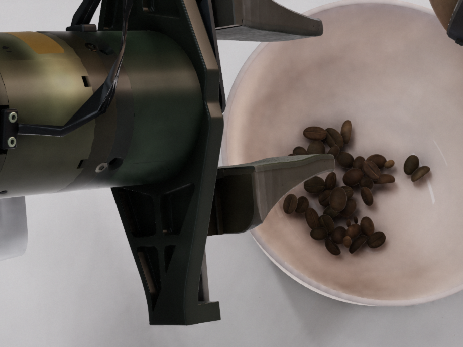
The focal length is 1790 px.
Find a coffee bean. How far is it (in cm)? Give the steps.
Position in the image: (375, 175)
Edge pixels: (363, 162), (379, 178)
Apparent size = sqrt((379 - 363)**2 + (178 - 162)**2) = 23 px
Physical size ~ 1.1 cm
Depth = focal length * physical size / apparent size = 1790 * 1.1 / 23 = 85.6 cm
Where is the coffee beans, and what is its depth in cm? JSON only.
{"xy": [318, 144], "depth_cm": 87.2}
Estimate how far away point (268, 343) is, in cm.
85.3
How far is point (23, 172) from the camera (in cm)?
59.4
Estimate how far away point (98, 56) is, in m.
0.617
